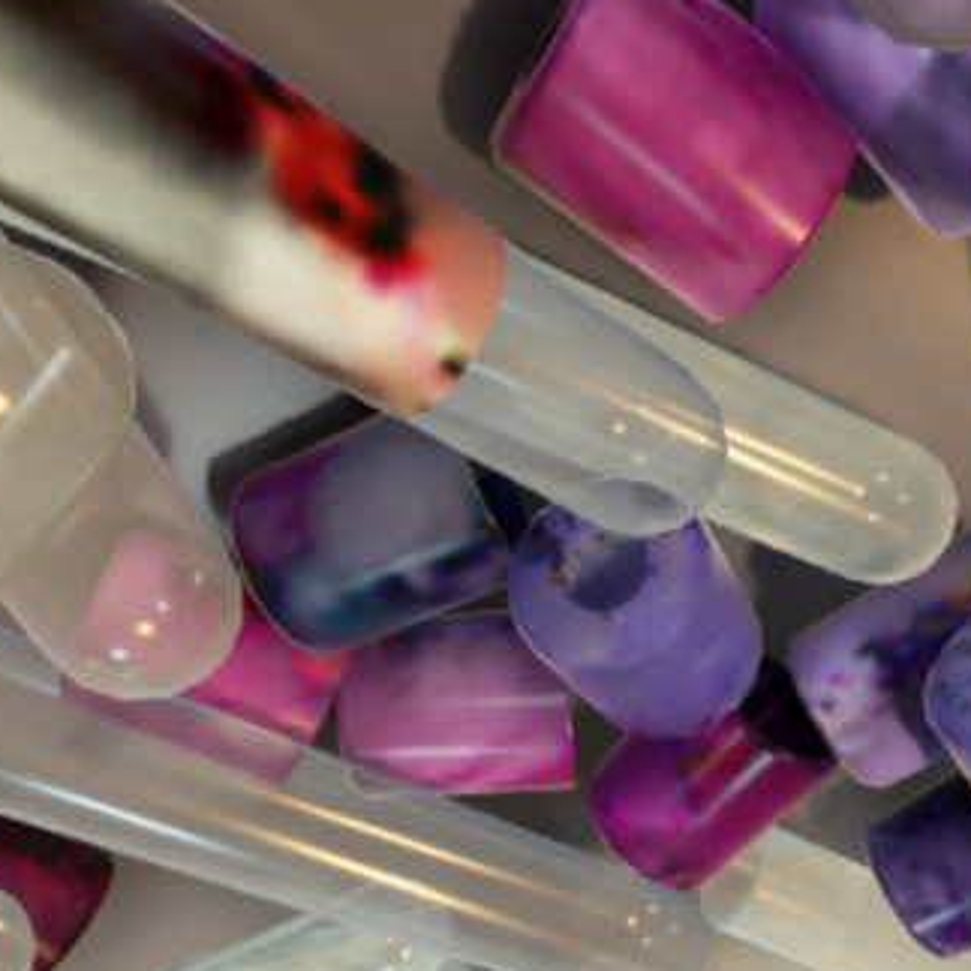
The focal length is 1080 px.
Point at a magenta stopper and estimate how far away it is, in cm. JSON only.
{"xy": [722, 118], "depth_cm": 6.4}
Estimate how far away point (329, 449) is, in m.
0.080
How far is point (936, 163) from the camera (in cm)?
6.6
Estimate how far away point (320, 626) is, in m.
0.081
